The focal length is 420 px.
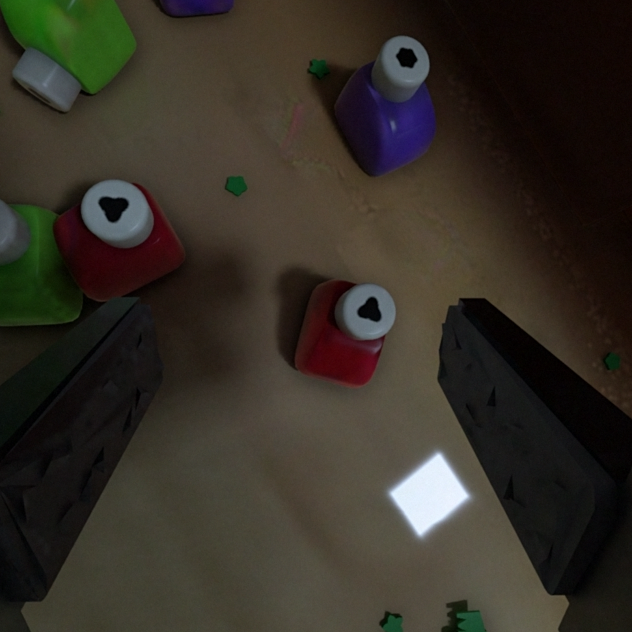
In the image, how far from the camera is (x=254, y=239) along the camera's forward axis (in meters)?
0.139

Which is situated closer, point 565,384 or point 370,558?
point 565,384

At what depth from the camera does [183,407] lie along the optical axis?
13.0 centimetres

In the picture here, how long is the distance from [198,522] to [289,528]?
2.9cm

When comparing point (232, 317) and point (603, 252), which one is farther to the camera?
point (603, 252)

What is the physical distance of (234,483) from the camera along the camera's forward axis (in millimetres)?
130

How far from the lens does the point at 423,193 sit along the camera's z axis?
0.153 meters

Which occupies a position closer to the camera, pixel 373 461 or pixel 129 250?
pixel 129 250

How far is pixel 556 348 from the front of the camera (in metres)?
0.158

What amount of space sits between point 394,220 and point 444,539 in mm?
113

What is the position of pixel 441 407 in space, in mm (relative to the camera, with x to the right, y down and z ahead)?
(44, 32, 146)

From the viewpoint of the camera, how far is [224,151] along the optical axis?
141 millimetres

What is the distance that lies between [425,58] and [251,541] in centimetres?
15.6

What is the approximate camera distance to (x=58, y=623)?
0.117 m

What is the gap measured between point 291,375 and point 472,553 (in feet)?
0.290

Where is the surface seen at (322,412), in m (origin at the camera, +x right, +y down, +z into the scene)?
(0.002, 0.032, 0.138)

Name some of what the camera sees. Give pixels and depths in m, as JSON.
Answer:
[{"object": "green craft punch", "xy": [88, 23], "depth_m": 0.111}, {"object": "purple craft punch", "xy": [384, 106], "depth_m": 0.129}, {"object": "red craft punch", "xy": [131, 231], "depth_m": 0.102}]

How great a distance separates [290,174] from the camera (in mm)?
144
